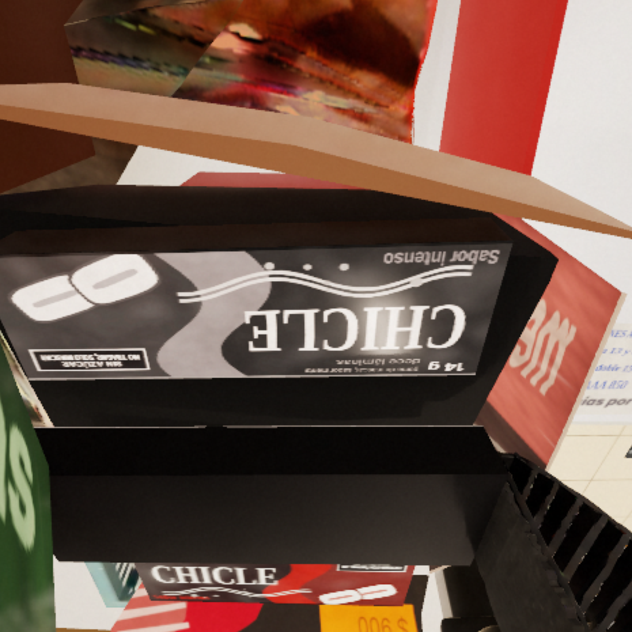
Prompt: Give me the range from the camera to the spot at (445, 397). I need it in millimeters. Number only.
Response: 106

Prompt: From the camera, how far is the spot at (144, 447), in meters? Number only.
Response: 0.080

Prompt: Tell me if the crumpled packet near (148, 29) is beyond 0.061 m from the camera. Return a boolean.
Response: True

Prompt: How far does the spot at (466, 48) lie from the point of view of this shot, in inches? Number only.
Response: 5.3

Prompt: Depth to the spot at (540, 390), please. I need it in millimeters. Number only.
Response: 95

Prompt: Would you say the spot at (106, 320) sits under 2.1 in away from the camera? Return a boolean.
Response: False

